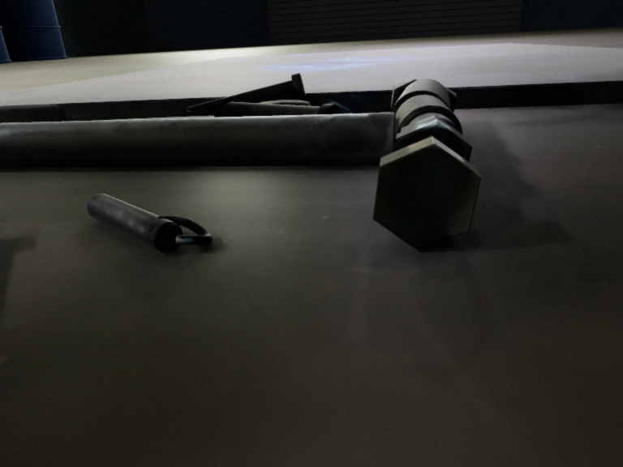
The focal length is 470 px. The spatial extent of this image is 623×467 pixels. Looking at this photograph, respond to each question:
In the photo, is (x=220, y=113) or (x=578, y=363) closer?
(x=578, y=363)

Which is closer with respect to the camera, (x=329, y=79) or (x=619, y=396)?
(x=619, y=396)

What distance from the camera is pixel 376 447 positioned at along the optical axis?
7.9 centimetres

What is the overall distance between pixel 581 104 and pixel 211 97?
1.070ft

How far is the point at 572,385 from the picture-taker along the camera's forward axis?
90 millimetres

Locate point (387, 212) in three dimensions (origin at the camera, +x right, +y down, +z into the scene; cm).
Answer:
(2.4, -0.7, 14.4)

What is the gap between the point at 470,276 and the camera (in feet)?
0.434

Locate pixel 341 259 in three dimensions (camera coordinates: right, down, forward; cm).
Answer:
(1.0, 0.8, 14.6)

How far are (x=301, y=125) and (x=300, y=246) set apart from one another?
9.9 cm

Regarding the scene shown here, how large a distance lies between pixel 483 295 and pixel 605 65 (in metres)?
0.549

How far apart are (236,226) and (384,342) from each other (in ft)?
0.292

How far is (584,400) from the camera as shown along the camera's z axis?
0.284ft

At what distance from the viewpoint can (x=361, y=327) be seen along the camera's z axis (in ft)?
0.367

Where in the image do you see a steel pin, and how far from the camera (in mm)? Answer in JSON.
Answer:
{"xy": [131, 224], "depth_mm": 162}

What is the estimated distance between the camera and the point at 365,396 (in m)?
0.091

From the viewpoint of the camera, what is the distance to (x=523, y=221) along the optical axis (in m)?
0.167

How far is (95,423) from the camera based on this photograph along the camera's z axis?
0.087 meters

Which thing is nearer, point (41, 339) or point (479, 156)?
point (41, 339)
